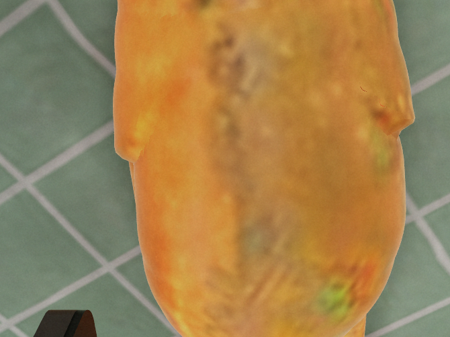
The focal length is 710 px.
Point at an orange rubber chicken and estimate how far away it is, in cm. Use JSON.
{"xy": [215, 131], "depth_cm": 14.4}
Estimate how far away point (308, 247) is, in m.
0.153
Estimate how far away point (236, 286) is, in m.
0.155
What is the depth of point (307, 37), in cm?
14.1
